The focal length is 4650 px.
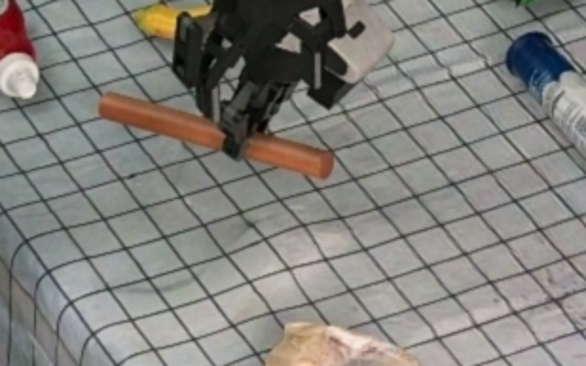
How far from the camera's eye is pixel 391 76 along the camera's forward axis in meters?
4.356

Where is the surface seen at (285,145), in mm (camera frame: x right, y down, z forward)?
(-7, -34, 4130)

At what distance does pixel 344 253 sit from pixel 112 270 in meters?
0.207

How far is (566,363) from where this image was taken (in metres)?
4.025

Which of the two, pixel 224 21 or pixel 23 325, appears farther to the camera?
pixel 23 325

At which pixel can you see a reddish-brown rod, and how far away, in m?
[190,133], 4.176 m

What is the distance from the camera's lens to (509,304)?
160.94 inches

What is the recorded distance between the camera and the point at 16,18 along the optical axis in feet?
14.322

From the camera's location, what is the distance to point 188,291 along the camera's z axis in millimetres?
4108

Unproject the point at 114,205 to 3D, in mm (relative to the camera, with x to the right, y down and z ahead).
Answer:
(-161, 21, 4205)

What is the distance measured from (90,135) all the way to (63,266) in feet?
0.650

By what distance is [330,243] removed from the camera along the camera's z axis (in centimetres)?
415.6

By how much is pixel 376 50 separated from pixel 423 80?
1.129 feet

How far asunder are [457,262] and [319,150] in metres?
0.160

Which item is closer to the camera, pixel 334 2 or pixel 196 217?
pixel 334 2

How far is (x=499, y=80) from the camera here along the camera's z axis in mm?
4350

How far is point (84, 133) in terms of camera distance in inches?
168.97
